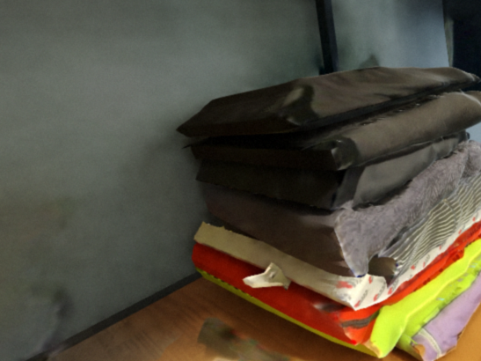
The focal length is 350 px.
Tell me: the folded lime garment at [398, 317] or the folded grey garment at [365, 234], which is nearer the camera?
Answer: the folded grey garment
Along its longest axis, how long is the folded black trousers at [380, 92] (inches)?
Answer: 11.7 inches
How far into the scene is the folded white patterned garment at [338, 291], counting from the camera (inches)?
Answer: 9.5 inches
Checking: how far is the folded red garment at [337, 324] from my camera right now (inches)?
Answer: 9.3 inches
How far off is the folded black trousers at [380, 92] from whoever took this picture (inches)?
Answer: 10.6 inches
